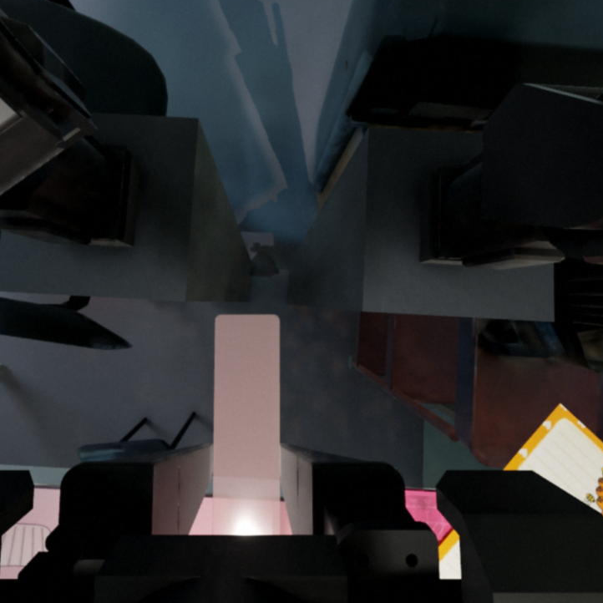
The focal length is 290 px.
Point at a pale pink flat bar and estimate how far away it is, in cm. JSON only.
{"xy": [253, 439], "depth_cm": 15.3}
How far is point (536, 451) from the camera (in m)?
0.203
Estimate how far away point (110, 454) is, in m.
0.680
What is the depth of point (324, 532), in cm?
8.9
